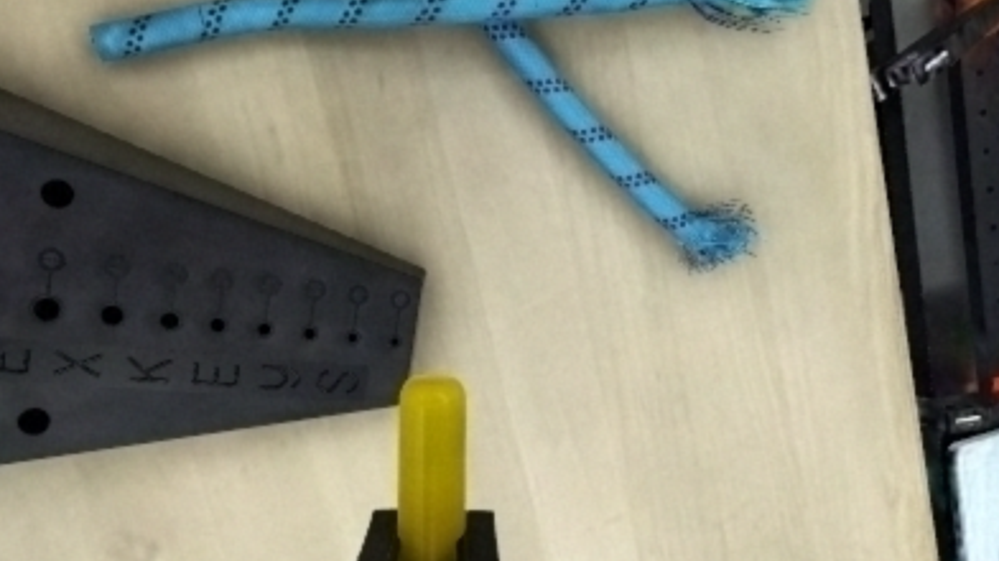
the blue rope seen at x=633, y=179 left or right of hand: right
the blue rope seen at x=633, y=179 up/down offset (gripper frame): 3 inches up
